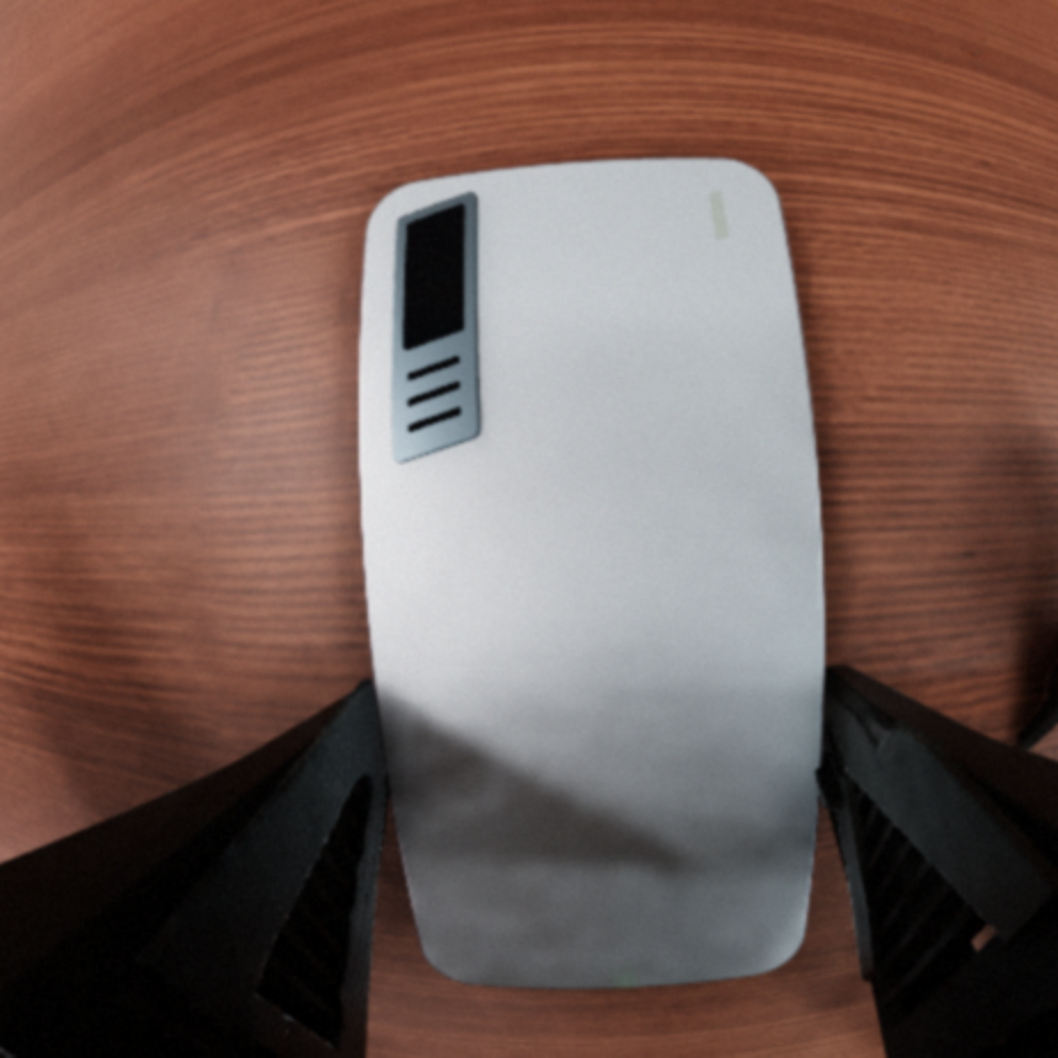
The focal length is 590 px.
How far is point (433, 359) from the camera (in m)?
0.085
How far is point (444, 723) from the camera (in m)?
0.085
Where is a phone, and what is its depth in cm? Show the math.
Pixel: (560, 396)
Opposite edges: (363, 588), (824, 561)
Span in pixels = √((824 − 363)² + (588 − 561)²) = 462 px
Real span ≈ 7.1 cm
Distance = focal length × real span / span in pixels = 590 × 7.1 / 462 = 9.1 cm
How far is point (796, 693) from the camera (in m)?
0.083
